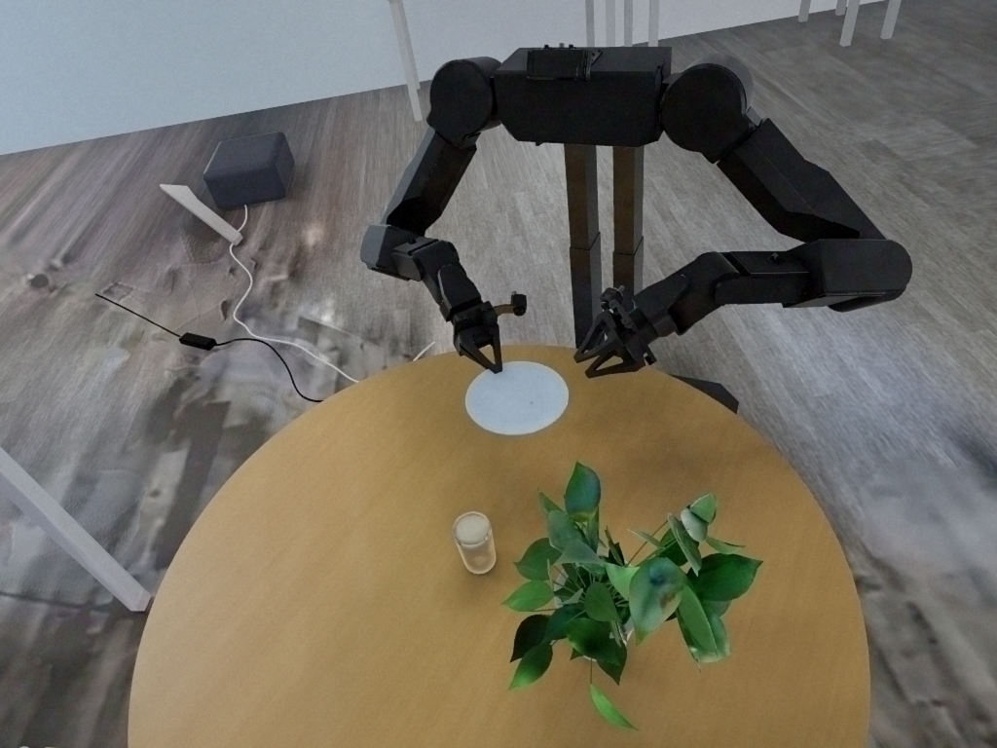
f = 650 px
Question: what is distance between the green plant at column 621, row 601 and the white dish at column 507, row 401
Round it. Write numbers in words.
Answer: Thirty-six centimetres.

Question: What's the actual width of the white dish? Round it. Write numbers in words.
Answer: Sixteen centimetres.

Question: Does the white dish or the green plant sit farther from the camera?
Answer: The white dish.

